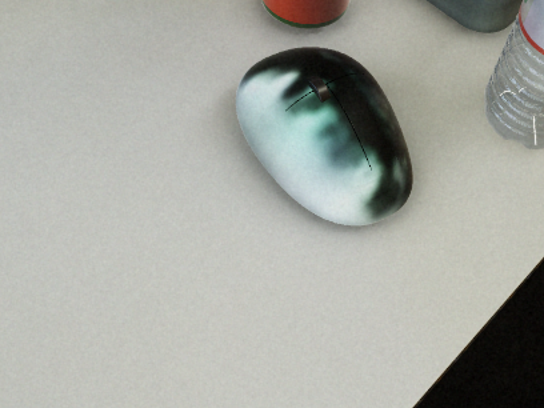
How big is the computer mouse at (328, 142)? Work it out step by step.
Physical size ≈ 12.0 cm
Edges: (283, 50), (369, 223)
Size in pixels = sqrt((369 - 283)^2 + (223 - 50)^2) = 193 px
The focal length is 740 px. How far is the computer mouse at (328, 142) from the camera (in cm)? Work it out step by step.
Depth = focal length * physical size / size in pixels = 740 * 12.0 / 193 = 46.0 cm
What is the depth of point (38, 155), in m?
0.466
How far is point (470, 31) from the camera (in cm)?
55.9
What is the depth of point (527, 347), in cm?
120.3
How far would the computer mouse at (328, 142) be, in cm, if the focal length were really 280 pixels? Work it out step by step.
Depth = focal length * physical size / size in pixels = 280 * 12.0 / 193 = 17.4 cm
